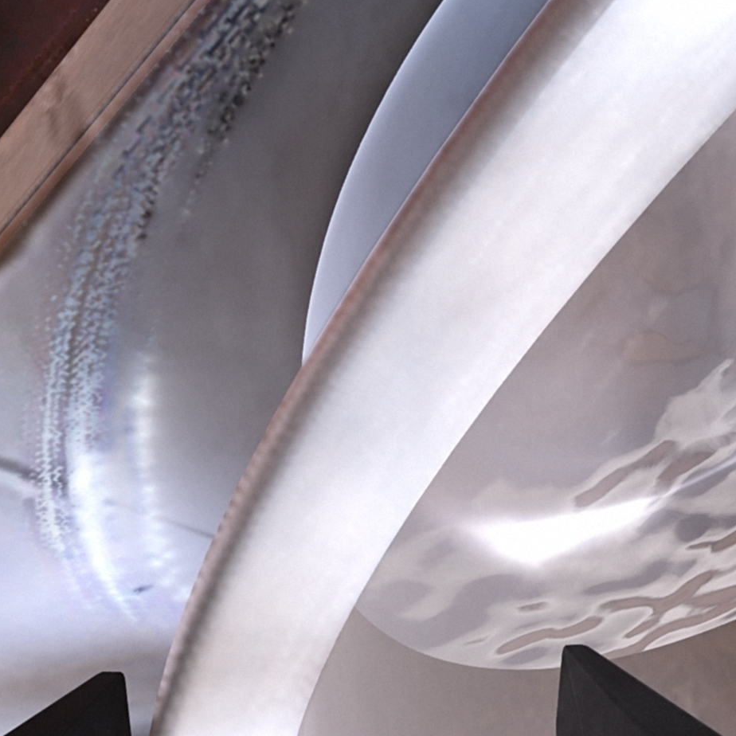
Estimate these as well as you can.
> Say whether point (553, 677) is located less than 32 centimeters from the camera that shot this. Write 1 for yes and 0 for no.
1
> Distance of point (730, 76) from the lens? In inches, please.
1.5
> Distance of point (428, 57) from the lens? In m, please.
0.104
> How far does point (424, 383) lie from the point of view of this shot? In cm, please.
4.6
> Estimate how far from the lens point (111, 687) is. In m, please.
0.089
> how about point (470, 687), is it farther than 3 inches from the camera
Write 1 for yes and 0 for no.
1
